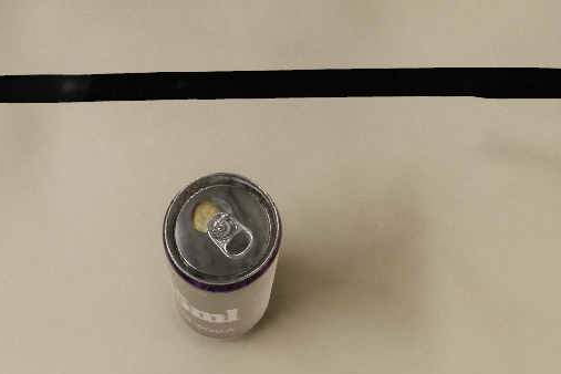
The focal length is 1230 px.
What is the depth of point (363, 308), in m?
0.716
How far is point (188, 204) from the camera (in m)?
0.579
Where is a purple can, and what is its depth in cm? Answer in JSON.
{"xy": [235, 268], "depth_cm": 57.0}
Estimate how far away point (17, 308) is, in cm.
71.8
